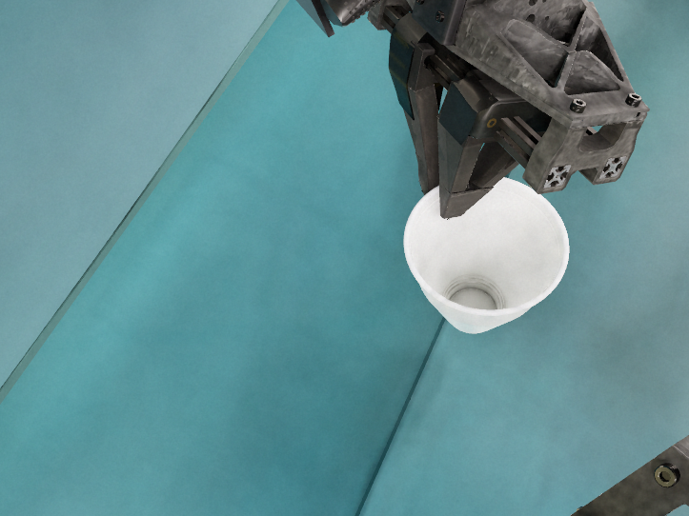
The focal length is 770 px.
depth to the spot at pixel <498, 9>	0.309 metres.
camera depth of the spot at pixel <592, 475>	0.439 metres.
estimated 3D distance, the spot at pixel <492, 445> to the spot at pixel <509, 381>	0.041 metres.
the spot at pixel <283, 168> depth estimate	0.551 metres.
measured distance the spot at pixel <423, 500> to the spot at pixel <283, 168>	0.249 metres.
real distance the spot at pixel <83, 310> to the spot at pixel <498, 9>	0.332 metres.
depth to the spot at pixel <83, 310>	0.502 metres.
